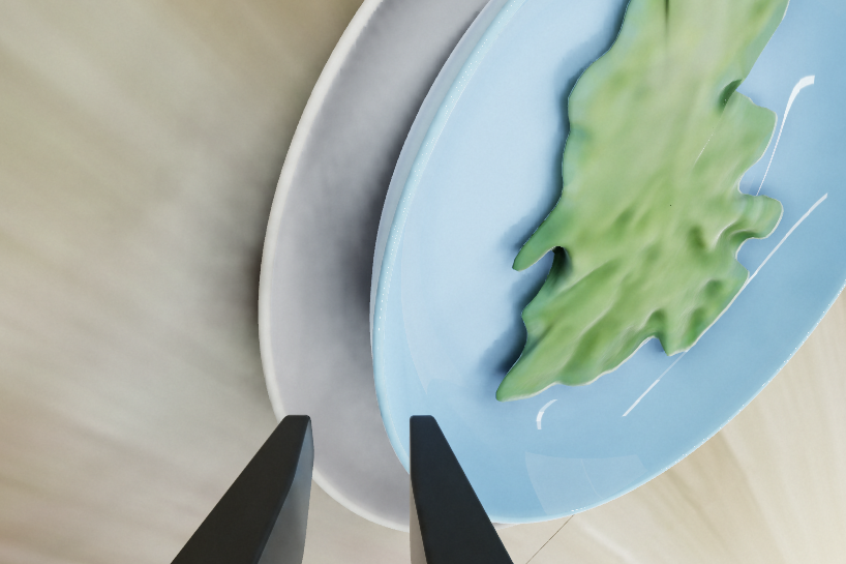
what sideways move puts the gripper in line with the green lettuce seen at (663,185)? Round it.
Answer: 8cm right
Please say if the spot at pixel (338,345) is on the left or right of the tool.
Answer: Left
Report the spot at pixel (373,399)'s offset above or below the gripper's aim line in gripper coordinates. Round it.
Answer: 5cm down
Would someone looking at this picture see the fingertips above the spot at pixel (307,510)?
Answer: Yep
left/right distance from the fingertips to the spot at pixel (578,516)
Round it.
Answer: 9cm right
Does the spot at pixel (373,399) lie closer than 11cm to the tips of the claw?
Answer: Yep
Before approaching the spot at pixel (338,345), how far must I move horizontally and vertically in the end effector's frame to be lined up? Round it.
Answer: 1cm left, 2cm down
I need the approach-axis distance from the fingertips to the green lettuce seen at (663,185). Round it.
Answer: 8cm
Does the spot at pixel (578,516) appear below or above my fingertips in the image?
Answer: Below
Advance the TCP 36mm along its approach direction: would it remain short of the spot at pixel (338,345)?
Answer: Yep
